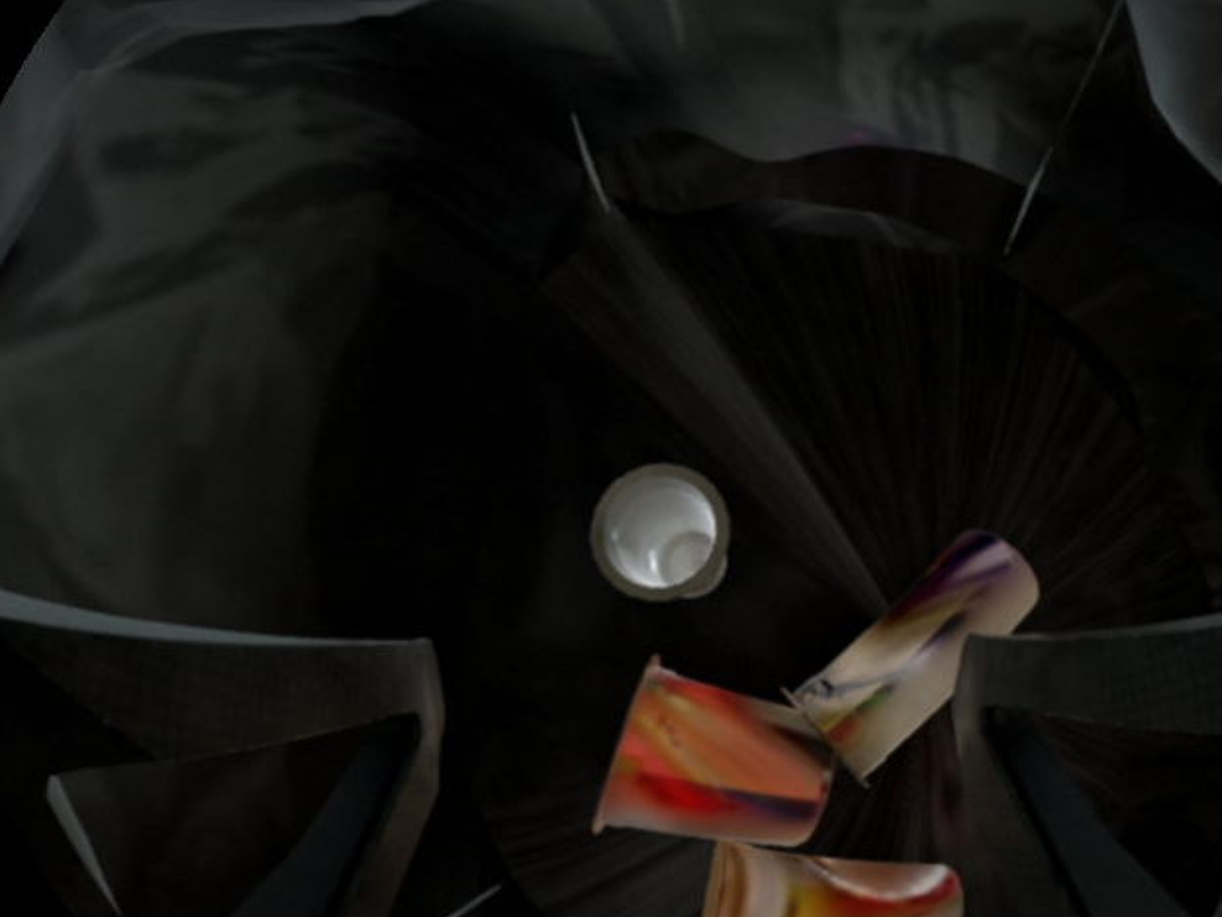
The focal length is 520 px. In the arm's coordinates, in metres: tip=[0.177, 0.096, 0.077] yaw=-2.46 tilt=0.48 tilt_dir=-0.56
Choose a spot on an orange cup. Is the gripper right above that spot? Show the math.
Orange cup: pixel (680, 765)
Where the gripper would land: (740, 670)
Error right in the image ≈ -0.013 m
Error up in the image ≈ -0.024 m
Image right, in the arm's axes = (cos(yaw), sin(yaw)) = (cos(-2.46), sin(-2.46)) = (-0.777, -0.630)
Image up, in the arm's axes = (-sin(yaw), cos(yaw)) = (0.630, -0.777)
Move = error right * image right + error up * image up = -0.013 * (-0.777, -0.630) + (-0.024) * (0.630, -0.777) = (-0.005, 0.027) m
New position = tip + move = (0.177, 0.096) + (-0.005, 0.027) = (0.172, 0.123) m
Distance to move = sqrt((-0.005)^2 + 0.027^2) = 0.027 m
Lined up (within 0.02 m)? 0.027 >= 0.02, so no
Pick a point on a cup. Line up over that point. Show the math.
Cup: pixel (657, 541)
Where the gripper would land: (740, 670)
Error right in the image ≈ -0.028 m
Error up in the image ≈ 0.047 m
Image right, in the arm's axes = (cos(yaw), sin(yaw)) = (cos(-2.46), sin(-2.46)) = (-0.777, -0.630)
Image up, in the arm's axes = (-sin(yaw), cos(yaw)) = (0.630, -0.777)
Move = error right * image right + error up * image up = -0.028 * (-0.777, -0.630) + 0.047 * (0.630, -0.777) = (0.051, -0.019) m
New position = tip + move = (0.177, 0.096) + (0.051, -0.019) = (0.228, 0.077) m
Distance to move = sqrt(0.051^2 + (-0.019)^2) = 0.054 m
Lined up before the move (within 0.02 m)? 0.054 >= 0.02, so no
